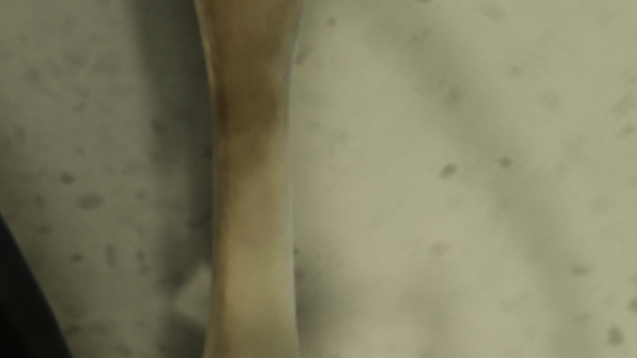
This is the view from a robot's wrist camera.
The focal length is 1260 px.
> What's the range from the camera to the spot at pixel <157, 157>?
The spot at pixel <157, 157> sits about 9.1 in away.
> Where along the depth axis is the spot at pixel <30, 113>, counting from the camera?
Approximately 8.9 in.
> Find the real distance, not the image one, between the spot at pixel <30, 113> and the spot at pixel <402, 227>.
The distance is about 2.9 in.
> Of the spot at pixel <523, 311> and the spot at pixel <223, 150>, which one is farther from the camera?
The spot at pixel <523, 311> is further away.
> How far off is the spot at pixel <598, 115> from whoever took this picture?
Estimated at 9.2 in.
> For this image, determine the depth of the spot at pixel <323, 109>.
9.0 in, roughly.
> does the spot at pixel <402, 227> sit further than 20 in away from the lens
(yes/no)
no
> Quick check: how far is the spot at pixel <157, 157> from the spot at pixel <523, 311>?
3.1 in or so.
